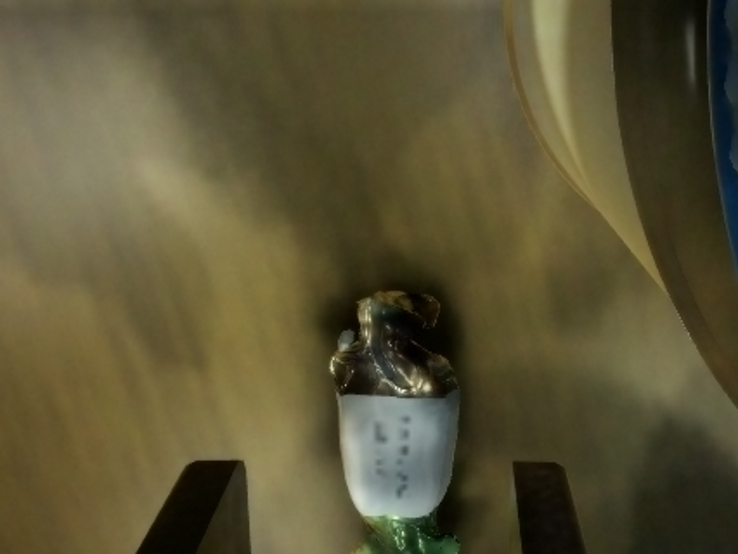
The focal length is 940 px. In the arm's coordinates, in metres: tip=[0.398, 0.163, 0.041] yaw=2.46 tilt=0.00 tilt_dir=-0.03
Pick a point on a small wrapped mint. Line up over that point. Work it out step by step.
Small wrapped mint: at (420, 399)
Spot straight below the gripper: (386, 440)
Offset right in the image ≈ 0.005 m
Offset up in the image ≈ 0.008 m
Image right, in the arm's axes = (cos(yaw), sin(yaw)) = (cos(2.46), sin(2.46)) = (-0.777, 0.630)
Image up, in the arm's axes = (-sin(yaw), cos(yaw)) = (-0.630, -0.777)
Move = offset right × image right + offset up × image up = 0.005 × (-0.777, 0.630) + 0.008 × (-0.630, -0.777) = (-0.009, -0.003) m
New position = tip + move = (0.398, 0.163) + (-0.009, -0.003) = (0.389, 0.160) m
Distance to move = √((-0.009)² + (-0.003)²) = 0.009 m
Lined up to begin with (within 0.02 m)? 0.009 < 0.02, so yes
